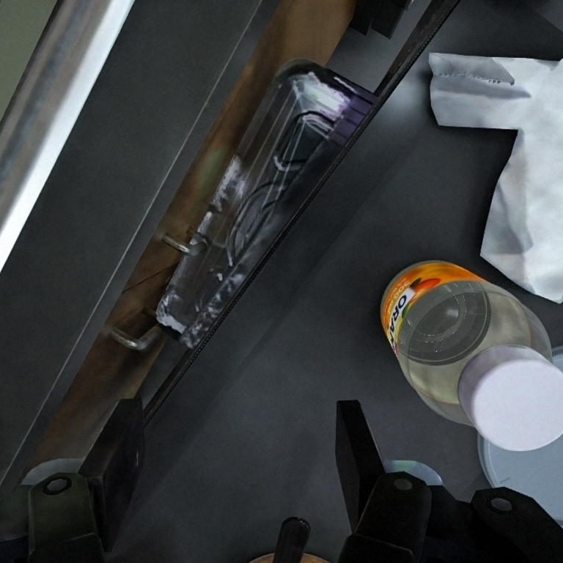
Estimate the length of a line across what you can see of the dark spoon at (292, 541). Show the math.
Actual span ≈ 1.6 cm
Edge pixels: (277, 538), (306, 545)
Apparent span = sqrt((306 - 277)^2 + (545 - 538)^2) = 30 px
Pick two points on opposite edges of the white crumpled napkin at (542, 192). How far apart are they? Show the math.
Actual span ≈ 13.3 cm
Edge pixels: (532, 58), (550, 299)
Apparent span = sqrt((550 - 532)^2 + (299 - 58)^2) = 242 px
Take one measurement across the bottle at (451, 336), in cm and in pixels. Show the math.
Actual span ≈ 5.7 cm
Edge pixels: (404, 375), (508, 292)
Apparent span = sqrt((508 - 404)^2 + (375 - 292)^2) = 133 px
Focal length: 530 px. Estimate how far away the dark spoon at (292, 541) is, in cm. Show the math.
Depth = focal length * actual span / apparent span = 530 * 1.6 / 30 = 28.3 cm
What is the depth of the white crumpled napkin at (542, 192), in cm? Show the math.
Depth = focal length * actual span / apparent span = 530 * 13.3 / 242 = 29.1 cm
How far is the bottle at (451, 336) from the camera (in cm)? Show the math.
Depth = focal length * actual span / apparent span = 530 * 5.7 / 133 = 22.7 cm
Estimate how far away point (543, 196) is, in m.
0.277
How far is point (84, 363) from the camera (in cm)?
48.2
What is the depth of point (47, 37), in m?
0.272
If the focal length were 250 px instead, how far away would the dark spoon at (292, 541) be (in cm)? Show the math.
Depth = focal length * actual span / apparent span = 250 * 1.6 / 30 = 13.3 cm
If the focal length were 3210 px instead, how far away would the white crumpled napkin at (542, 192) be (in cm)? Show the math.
Depth = focal length * actual span / apparent span = 3210 * 13.3 / 242 = 176.4 cm
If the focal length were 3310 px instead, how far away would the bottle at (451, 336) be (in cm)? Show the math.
Depth = focal length * actual span / apparent span = 3310 * 5.7 / 133 = 141.9 cm
